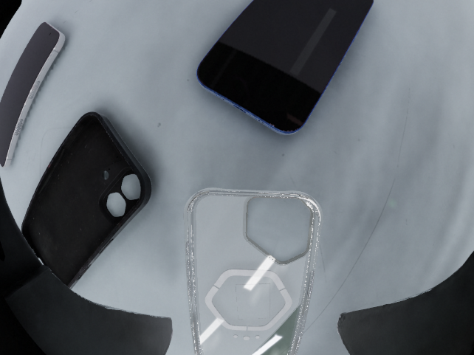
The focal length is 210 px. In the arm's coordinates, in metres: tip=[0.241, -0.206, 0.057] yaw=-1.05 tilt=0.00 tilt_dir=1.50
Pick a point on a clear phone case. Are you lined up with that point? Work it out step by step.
Clear phone case: pixel (235, 328)
Going straight down, the gripper lands at: (254, 285)
Offset right in the image ≈ -0.012 m
Offset up in the image ≈ -0.039 m
Image right, in the arm's axes = (cos(yaw), sin(yaw)) = (cos(-1.05), sin(-1.05)) = (0.498, -0.867)
Image up, in the arm's axes = (-sin(yaw), cos(yaw)) = (0.867, 0.498)
Move = offset right × image right + offset up × image up = -0.012 × (0.498, -0.867) + (-0.039) × (0.867, 0.498) = (-0.040, -0.009) m
Target = tip + move = (0.241, -0.206) + (-0.040, -0.009) = (0.201, -0.215) m
Distance to move = √((-0.040)² + (-0.009)²) = 0.041 m
Lined up (within 0.02 m)? 0.041 ≥ 0.02, so no
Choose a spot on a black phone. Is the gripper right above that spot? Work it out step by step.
Black phone: pixel (303, 37)
Going straight down, the gripper lands at: (254, 285)
Offset right in the image ≈ 0.030 m
Offset up in the image ≈ 0.155 m
Image right, in the arm's axes = (cos(yaw), sin(yaw)) = (cos(-1.05), sin(-1.05)) = (0.498, -0.867)
Image up, in the arm's axes = (-sin(yaw), cos(yaw)) = (0.867, 0.498)
Move = offset right × image right + offset up × image up = 0.030 × (0.498, -0.867) + 0.155 × (0.867, 0.498) = (0.149, 0.051) m
Target = tip + move = (0.241, -0.206) + (0.149, 0.051) = (0.390, -0.155) m
Distance to move = √(0.149² + 0.051²) = 0.157 m
Lined up (within 0.02 m)? 0.157 ≥ 0.02, so no
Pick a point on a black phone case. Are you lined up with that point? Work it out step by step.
Black phone case: pixel (85, 221)
Going straight down, the gripper lands at: (254, 285)
Offset right in the image ≈ -0.119 m
Offset up in the image ≈ 0.036 m
Image right, in the arm's axes = (cos(yaw), sin(yaw)) = (cos(-1.05), sin(-1.05)) = (0.498, -0.867)
Image up, in the arm's axes = (-sin(yaw), cos(yaw)) = (0.867, 0.498)
Move = offset right × image right + offset up × image up = -0.119 × (0.498, -0.867) + 0.036 × (0.867, 0.498) = (-0.028, 0.121) m
Target = tip + move = (0.241, -0.206) + (-0.028, 0.121) = (0.213, -0.085) m
Distance to move = √((-0.028)² + 0.121²) = 0.124 m
Lined up (within 0.02 m)? 0.124 ≥ 0.02, so no
